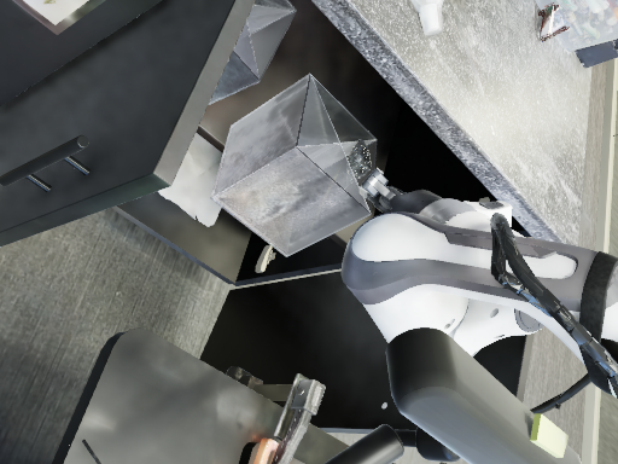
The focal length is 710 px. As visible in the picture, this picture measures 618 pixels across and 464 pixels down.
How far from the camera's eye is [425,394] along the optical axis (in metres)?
0.294

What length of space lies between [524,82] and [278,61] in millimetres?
415

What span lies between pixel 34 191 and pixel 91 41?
0.822ft

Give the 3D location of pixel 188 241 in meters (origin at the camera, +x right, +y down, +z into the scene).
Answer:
(-0.243, 0.018, 1.436)

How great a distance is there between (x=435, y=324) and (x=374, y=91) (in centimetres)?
79.3

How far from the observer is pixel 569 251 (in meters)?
0.575

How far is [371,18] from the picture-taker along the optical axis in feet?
2.410

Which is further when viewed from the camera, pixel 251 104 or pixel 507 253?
pixel 251 104

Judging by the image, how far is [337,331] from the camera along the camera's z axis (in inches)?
47.42

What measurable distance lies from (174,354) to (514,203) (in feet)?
1.771

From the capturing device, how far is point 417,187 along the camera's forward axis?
1.273 meters

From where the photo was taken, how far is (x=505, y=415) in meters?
0.327

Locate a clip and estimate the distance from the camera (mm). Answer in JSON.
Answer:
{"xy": [546, 23], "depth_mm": 1031}

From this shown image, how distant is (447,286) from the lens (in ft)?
2.020

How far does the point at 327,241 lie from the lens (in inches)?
53.85

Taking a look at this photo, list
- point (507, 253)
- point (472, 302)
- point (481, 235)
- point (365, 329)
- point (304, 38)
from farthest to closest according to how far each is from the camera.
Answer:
1. point (304, 38)
2. point (365, 329)
3. point (472, 302)
4. point (481, 235)
5. point (507, 253)

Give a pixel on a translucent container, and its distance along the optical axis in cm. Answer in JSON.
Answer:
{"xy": [287, 139], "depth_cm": 88.0}

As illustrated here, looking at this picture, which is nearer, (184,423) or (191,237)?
(184,423)

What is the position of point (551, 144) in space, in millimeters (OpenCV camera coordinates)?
(346, -125, 1013)
